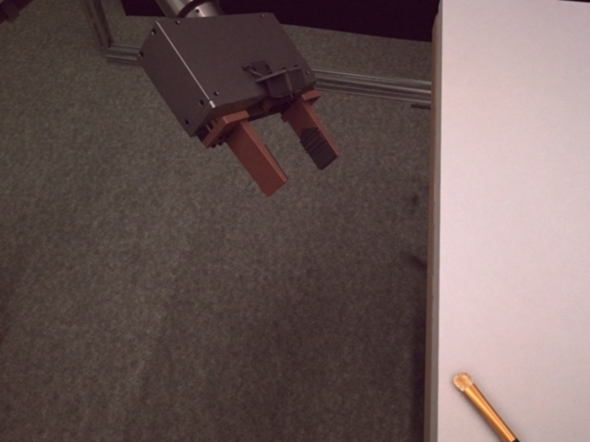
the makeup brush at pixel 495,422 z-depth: 11.2 in
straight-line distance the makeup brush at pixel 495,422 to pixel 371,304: 29.6 in
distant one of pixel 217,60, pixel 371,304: pixel 371,304
